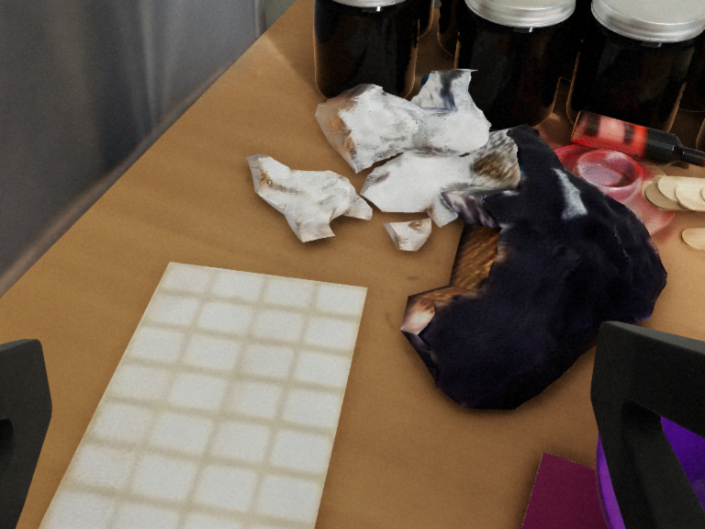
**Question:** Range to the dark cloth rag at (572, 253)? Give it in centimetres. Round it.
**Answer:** 43 cm

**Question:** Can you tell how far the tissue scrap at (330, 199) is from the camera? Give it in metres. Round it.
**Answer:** 0.50 m

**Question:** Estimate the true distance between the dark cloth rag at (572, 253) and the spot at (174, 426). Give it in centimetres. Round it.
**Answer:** 22 cm

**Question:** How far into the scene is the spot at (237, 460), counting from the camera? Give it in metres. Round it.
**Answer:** 0.39 m

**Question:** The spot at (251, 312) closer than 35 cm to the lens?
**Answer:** no

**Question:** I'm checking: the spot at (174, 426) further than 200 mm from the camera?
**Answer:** yes

